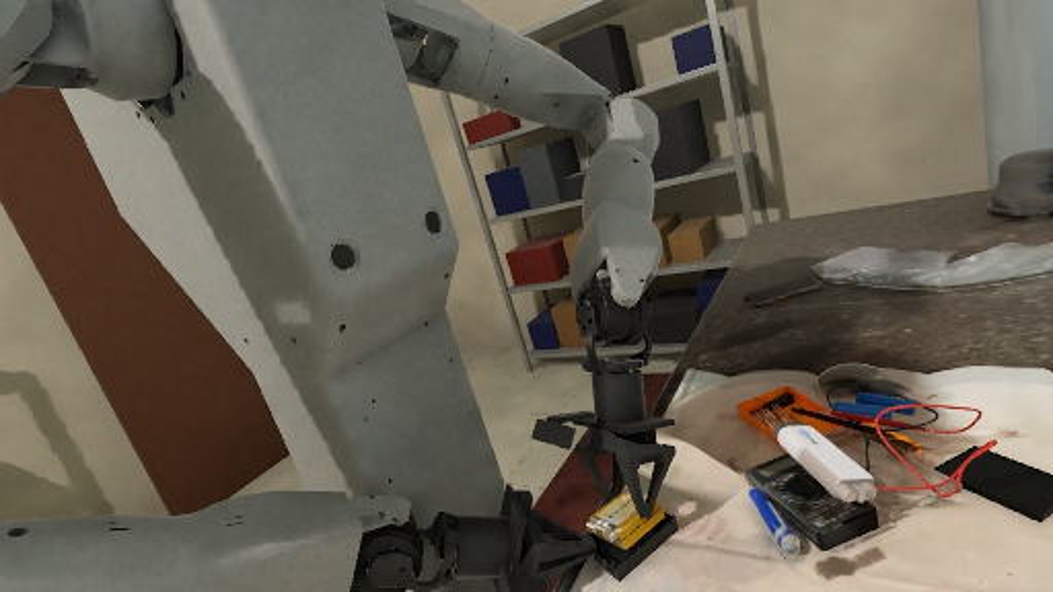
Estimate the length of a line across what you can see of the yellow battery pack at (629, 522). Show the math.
Physical size ~ 5.0 cm
Edge pixels: (612, 501), (641, 536)
Apparent size = sqrt((641 - 612)**2 + (536 - 501)**2) = 45 px
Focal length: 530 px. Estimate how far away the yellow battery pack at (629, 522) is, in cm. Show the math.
Depth = focal length * physical size / apparent size = 530 * 5.0 / 45 = 58.9 cm
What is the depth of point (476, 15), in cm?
73.5
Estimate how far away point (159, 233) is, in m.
0.62
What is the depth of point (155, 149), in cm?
54.6
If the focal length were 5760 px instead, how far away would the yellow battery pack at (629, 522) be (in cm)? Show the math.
Depth = focal length * physical size / apparent size = 5760 * 5.0 / 45 = 640.0 cm
